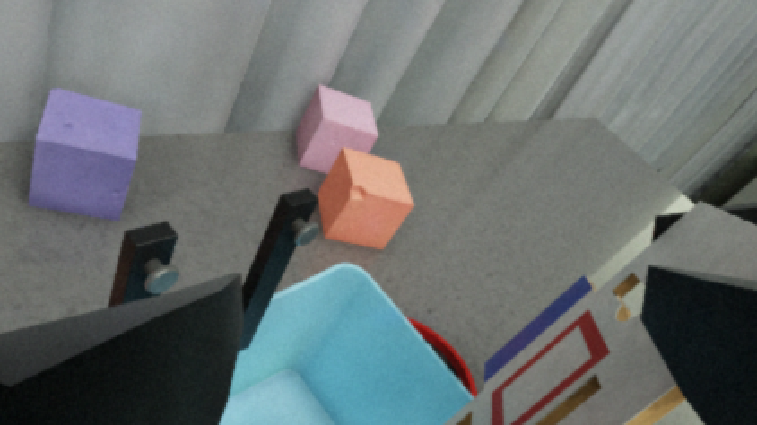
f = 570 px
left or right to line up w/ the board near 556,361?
right
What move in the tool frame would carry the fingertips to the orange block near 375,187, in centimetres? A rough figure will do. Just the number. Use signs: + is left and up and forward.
(-1, -6, 40)
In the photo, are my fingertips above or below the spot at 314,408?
above
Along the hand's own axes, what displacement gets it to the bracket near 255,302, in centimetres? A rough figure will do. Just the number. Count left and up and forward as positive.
(6, -7, 16)
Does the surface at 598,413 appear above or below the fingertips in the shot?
below
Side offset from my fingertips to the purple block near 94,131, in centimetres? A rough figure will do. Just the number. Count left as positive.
19
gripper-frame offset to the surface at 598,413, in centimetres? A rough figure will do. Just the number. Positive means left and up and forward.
(-4, -4, 2)
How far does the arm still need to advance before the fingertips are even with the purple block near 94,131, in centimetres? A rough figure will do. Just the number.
30
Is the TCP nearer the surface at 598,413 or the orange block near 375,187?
surface at 598,413
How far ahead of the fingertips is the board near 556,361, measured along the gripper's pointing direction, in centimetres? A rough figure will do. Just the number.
6
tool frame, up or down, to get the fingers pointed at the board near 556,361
down
